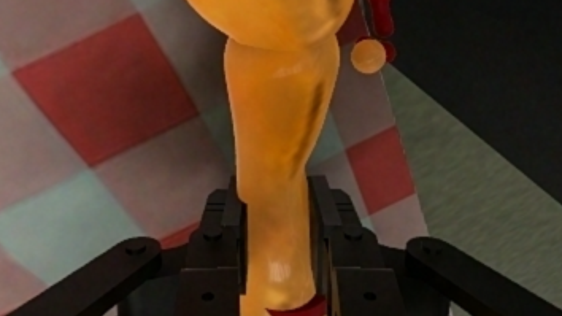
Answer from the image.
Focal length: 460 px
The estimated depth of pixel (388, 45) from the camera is 126 millimetres.
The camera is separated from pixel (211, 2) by 102 millimetres.
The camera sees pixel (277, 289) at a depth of 148 millimetres.
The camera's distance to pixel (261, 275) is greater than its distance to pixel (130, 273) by 43 millimetres.
